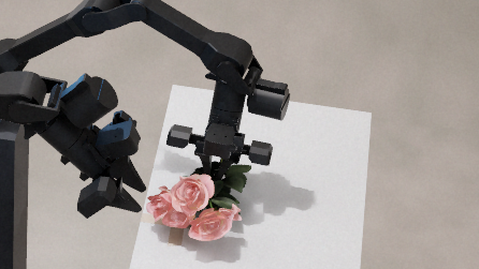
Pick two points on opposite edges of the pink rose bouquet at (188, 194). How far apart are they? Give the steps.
Actual size: about 14.1 cm
Edges: (159, 189), (236, 204)
Apparent size = sqrt((236 - 159)^2 + (204 - 189)^2) = 78 px
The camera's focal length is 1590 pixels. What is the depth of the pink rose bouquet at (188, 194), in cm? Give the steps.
Depth = focal length * actual size / apparent size = 1590 * 14.1 / 78 = 287.4 cm
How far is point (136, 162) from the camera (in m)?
4.111
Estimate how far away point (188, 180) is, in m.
2.746
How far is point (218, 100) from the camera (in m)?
2.782
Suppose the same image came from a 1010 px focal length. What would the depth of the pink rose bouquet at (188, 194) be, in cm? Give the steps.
Depth = focal length * actual size / apparent size = 1010 * 14.1 / 78 = 182.6 cm
